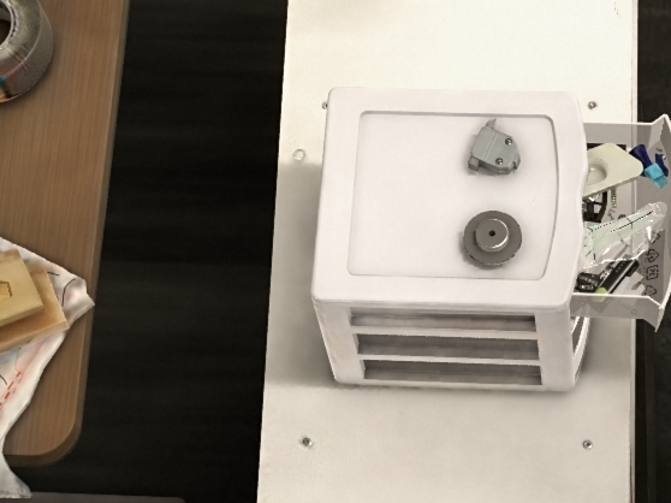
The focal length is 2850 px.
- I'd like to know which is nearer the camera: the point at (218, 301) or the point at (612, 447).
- Closer: the point at (612, 447)
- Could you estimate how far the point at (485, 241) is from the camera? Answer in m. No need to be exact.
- It's roughly 2.1 m from the lens.
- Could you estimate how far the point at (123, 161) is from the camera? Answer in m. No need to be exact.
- It's roughly 3.3 m from the lens.
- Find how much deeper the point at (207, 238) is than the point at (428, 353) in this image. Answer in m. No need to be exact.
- About 1.0 m further away.
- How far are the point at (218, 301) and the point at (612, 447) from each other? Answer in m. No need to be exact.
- That's roughly 1.0 m.
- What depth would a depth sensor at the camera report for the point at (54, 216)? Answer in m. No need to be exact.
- It's 2.5 m away.
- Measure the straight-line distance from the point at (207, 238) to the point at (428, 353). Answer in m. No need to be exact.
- Just about 1.0 m.
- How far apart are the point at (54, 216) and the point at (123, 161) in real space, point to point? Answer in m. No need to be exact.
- That's roughly 0.8 m.
